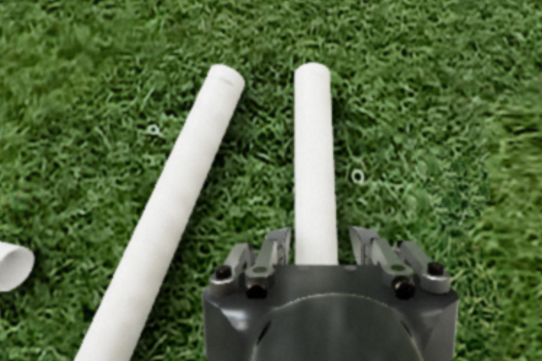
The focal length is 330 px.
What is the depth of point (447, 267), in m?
0.243
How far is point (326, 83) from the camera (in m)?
0.265
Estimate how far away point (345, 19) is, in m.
0.317
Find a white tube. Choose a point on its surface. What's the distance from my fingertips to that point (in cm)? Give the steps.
Where the fingertips would meet: at (320, 230), depth: about 23.6 cm
White tube: at (309, 192), depth: about 23.0 cm
Forward = object depth - fingertip depth = 23.0 - 23.6 = -0.6 cm
Right of the fingertips: about -0.8 cm
Down from the fingertips: about -2.7 cm
Straight-line distance = sqrt(forward^2 + right^2 + down^2) = sqrt((-0.6)^2 + (-0.8)^2 + (-2.7)^2) = 2.9 cm
